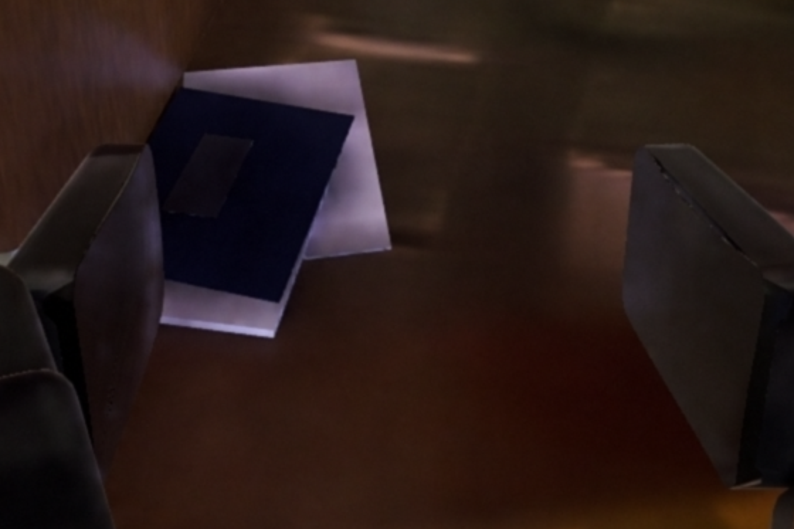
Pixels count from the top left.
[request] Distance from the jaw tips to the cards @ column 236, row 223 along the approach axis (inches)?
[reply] 4.5
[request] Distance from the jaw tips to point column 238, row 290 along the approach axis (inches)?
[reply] 3.7
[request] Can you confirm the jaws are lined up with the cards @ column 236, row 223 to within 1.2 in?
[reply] No.
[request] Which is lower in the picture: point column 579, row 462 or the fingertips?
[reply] Point column 579, row 462.
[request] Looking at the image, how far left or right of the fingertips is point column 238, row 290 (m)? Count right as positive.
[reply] -0.031
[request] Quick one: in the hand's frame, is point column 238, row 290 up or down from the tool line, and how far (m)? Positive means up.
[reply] -0.058
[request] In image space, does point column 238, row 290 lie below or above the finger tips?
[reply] Below.
